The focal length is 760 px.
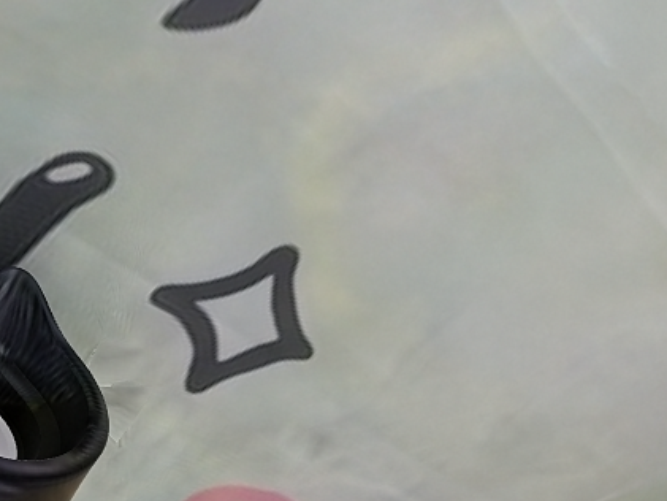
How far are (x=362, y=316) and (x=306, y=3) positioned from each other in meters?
0.13

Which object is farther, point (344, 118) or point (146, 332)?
point (146, 332)

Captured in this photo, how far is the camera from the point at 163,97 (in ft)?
0.80

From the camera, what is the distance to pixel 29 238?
0.28m

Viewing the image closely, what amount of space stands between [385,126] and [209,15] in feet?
0.24

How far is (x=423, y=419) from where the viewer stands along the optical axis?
35.0 cm

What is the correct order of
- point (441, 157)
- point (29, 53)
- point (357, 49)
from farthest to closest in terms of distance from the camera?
point (441, 157)
point (357, 49)
point (29, 53)

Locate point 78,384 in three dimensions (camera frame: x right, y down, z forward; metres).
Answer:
(-0.083, 0.044, 0.246)

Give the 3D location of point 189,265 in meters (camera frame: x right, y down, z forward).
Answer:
(-0.053, 0.006, 0.282)

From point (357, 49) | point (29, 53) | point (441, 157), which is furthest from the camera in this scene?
point (441, 157)

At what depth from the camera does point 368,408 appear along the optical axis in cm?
34.3

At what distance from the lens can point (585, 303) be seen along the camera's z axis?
0.33 m

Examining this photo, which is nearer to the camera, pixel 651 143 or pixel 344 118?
pixel 344 118

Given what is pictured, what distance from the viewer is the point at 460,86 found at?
276 mm

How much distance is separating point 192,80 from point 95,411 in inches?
4.25

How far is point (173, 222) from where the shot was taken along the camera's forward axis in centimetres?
27.2

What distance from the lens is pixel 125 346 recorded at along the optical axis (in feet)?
0.96

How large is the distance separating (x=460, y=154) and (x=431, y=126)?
0.02 metres

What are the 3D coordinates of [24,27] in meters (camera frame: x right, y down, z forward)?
(-0.088, -0.062, 0.226)

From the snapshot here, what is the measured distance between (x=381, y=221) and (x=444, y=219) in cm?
2.5

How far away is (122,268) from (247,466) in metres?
0.11

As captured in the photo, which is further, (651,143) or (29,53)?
(651,143)

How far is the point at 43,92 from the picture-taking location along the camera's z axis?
0.762 ft
